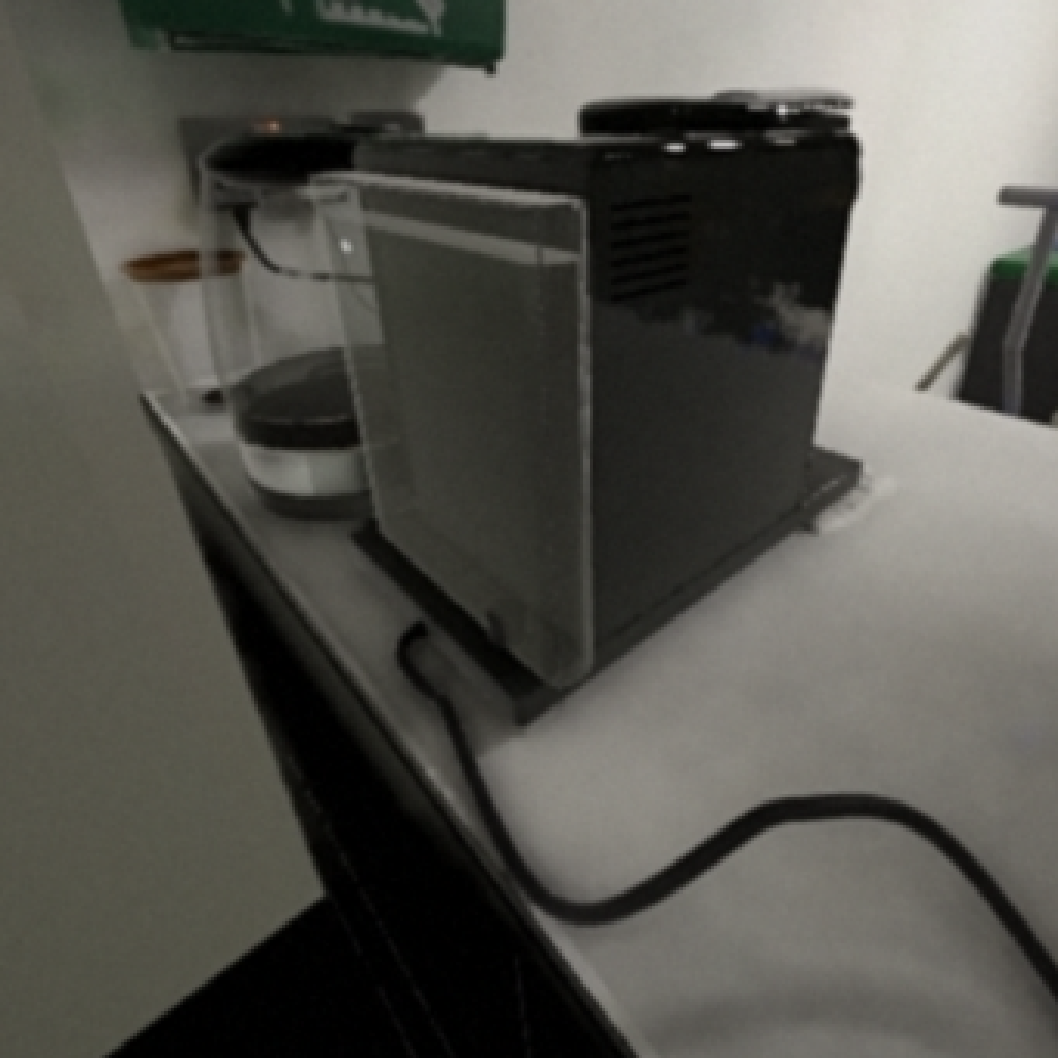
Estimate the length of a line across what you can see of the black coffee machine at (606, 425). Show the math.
True span: about 25.2 cm
Opposite edges: (606, 100), (606, 666)
Span in the image = 666 - 100 = 566 px
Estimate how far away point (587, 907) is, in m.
0.195
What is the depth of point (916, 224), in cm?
169.7
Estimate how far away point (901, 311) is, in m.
1.819
